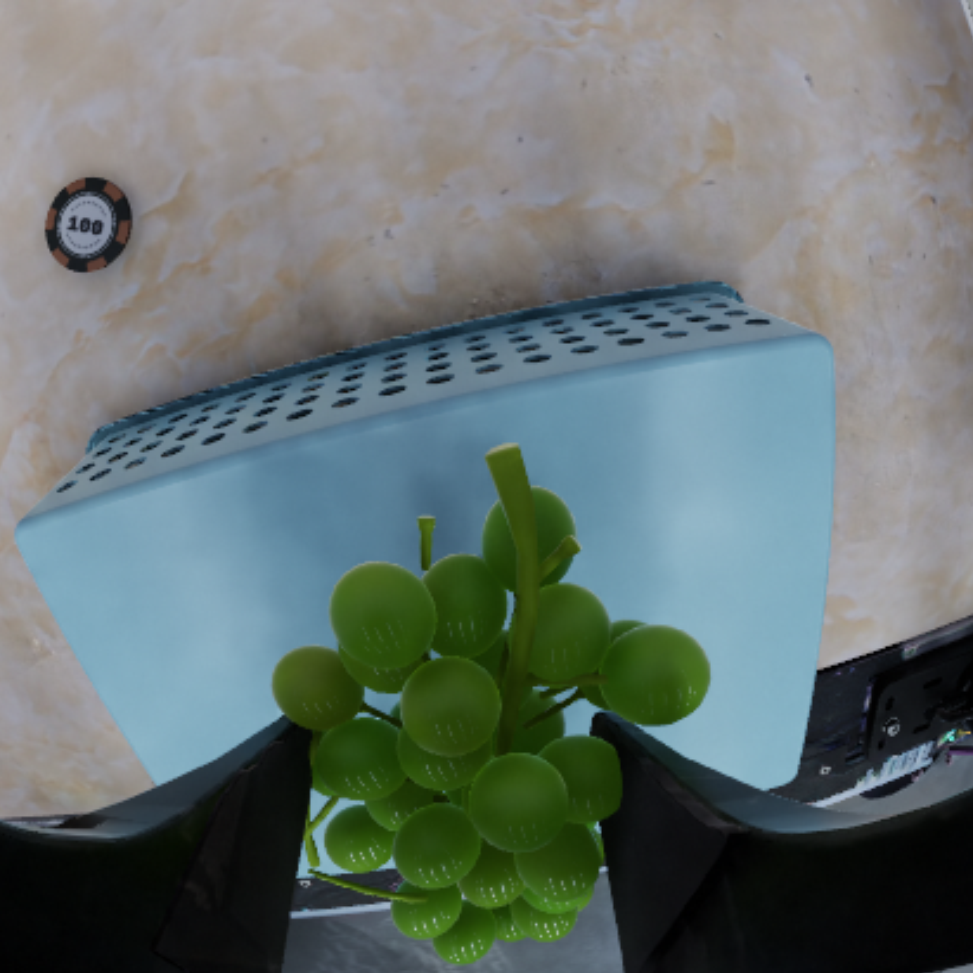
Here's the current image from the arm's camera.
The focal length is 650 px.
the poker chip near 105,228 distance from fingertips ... 22.5cm.
